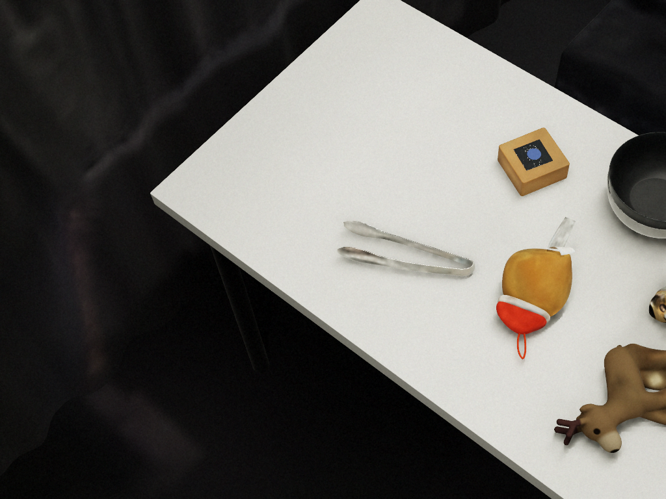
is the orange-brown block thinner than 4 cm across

No.

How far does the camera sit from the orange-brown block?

About 170 cm.

